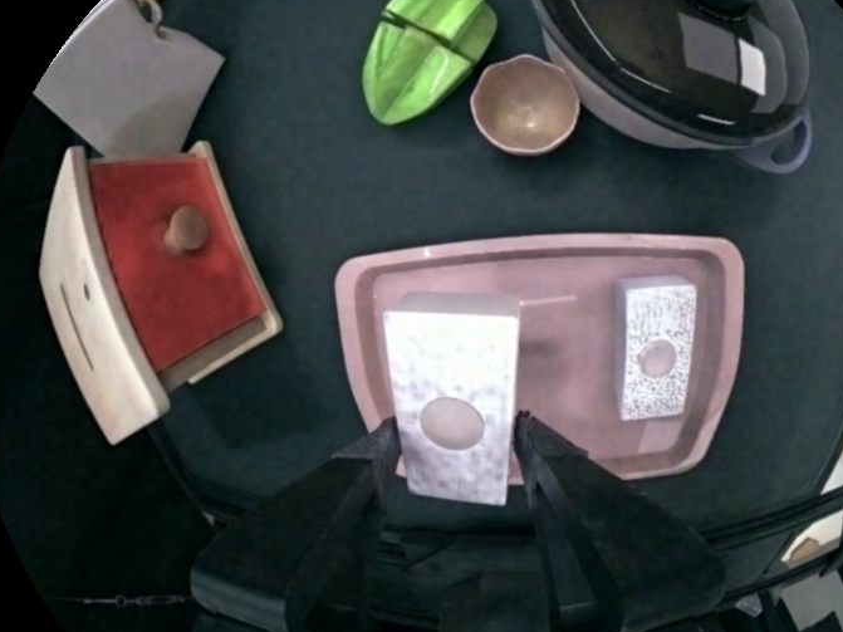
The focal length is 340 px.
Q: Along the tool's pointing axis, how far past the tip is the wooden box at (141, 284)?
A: 0.9 inches.
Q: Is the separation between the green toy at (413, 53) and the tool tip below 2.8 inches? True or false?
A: False.
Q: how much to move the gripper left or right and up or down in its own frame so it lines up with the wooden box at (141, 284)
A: 6.0 inches left / 1.9 inches up.
